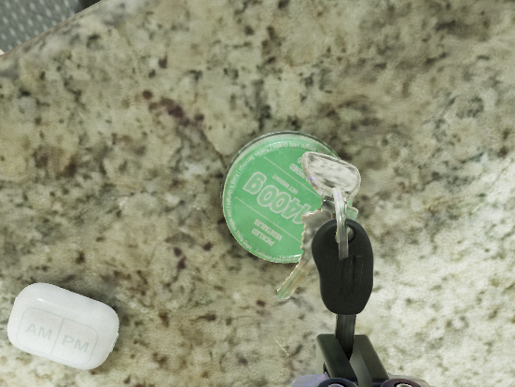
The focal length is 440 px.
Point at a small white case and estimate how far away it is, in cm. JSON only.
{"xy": [68, 325], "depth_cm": 25.2}
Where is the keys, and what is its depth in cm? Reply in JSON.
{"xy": [343, 289], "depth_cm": 14.7}
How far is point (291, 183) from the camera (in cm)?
23.4
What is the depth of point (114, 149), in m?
0.240
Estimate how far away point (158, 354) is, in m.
0.288
